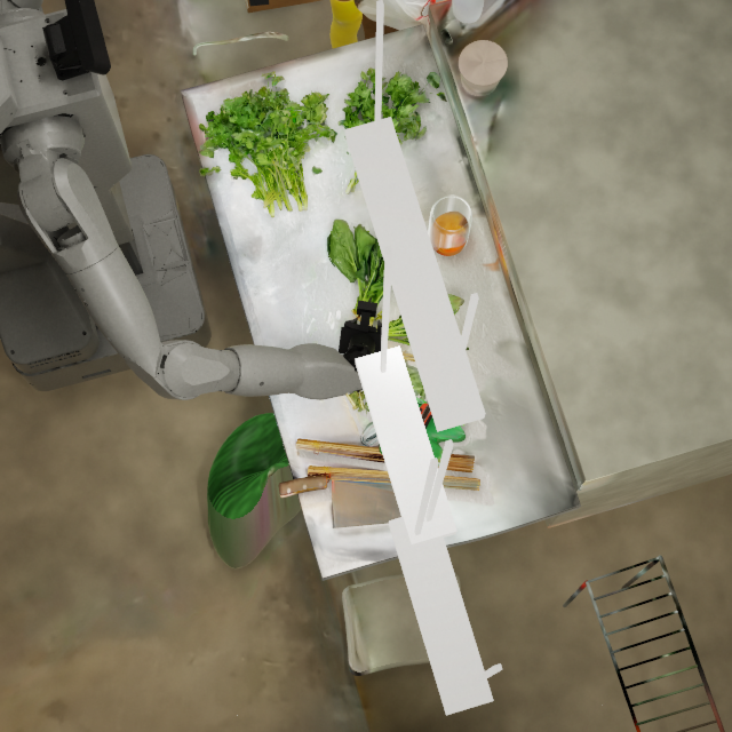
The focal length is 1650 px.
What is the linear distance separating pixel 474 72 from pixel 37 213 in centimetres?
111.2

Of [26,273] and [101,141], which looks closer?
[101,141]

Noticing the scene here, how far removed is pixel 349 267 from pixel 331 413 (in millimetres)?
341

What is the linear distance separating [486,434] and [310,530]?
1.473 feet

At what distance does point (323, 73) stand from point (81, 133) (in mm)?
916

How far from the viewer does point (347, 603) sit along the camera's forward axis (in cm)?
406.5

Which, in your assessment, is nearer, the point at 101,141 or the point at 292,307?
the point at 101,141

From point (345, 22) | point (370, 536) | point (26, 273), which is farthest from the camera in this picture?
point (345, 22)

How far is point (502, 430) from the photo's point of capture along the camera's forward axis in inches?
145.74

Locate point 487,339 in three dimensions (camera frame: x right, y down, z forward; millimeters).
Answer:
(277, -61, 3750)

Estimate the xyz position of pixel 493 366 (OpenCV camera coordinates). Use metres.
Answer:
(0.289, 0.001, 3.735)

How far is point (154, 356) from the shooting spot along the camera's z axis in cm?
319.5

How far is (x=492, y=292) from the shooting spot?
377.5cm

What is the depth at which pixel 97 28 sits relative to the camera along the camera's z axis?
297.2 cm

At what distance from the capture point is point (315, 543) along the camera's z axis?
3642 millimetres

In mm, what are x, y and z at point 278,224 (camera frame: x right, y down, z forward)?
(-202, -326, 3811)

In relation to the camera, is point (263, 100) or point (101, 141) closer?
point (101, 141)

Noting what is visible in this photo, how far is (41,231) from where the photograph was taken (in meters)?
3.094

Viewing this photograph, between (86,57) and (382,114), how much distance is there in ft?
3.533

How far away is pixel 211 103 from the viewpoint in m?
3.878

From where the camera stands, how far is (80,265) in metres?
3.105

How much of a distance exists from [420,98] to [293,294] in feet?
1.801

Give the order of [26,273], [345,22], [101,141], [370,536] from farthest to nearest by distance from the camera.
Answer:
[345,22] → [26,273] → [370,536] → [101,141]
